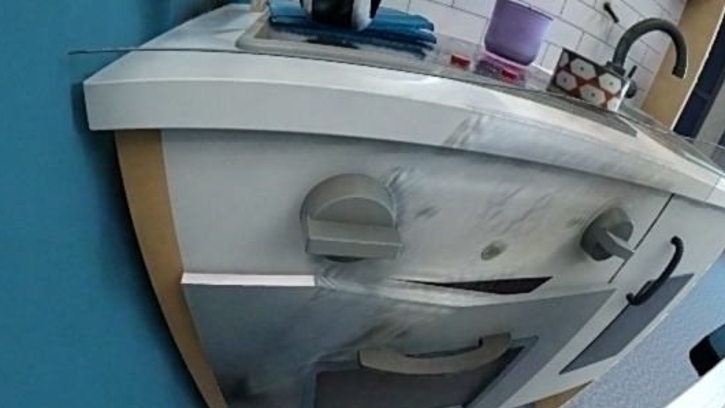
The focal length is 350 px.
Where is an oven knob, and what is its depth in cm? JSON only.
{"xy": [334, 229], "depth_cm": 13.4}
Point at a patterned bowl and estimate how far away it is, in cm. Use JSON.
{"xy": [610, 91], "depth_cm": 21.9}
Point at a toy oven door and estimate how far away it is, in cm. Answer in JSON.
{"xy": [411, 367], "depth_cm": 22.0}
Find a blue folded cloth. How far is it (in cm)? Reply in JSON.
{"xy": [379, 25], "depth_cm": 19.8}
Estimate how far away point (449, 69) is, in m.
0.16
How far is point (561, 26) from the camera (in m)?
0.37
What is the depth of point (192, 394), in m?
0.24
